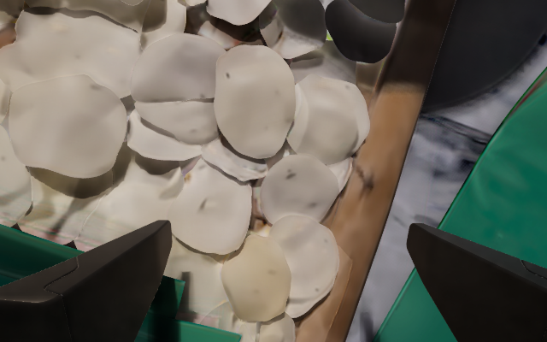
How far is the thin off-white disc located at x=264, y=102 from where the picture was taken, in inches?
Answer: approx. 5.9 inches
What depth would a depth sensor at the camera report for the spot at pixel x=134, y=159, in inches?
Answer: approx. 5.6 inches
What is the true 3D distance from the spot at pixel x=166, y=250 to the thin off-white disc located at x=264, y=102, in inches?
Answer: approx. 3.3 inches
